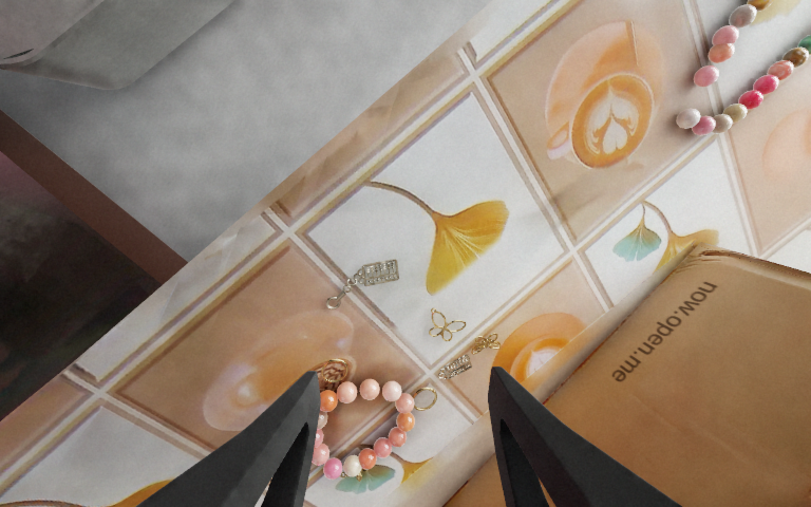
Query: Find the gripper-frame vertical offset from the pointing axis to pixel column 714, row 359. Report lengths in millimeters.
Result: Move 33 millimeters down.
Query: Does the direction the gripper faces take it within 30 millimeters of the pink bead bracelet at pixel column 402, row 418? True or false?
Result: false
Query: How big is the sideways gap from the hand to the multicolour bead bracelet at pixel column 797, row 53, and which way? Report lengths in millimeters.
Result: About 192 millimeters right, I think.
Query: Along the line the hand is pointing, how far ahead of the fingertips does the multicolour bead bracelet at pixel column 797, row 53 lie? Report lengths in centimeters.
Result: 11.7 centimeters in the pointing direction.
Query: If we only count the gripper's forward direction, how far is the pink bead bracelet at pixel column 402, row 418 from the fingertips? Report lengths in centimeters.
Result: Looks like 4.5 centimeters.
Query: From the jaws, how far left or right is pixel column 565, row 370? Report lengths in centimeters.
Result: About 9.7 centimeters right, I think.
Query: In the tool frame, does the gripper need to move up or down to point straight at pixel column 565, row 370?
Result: Move down.
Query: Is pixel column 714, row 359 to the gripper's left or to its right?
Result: Right, that's it.
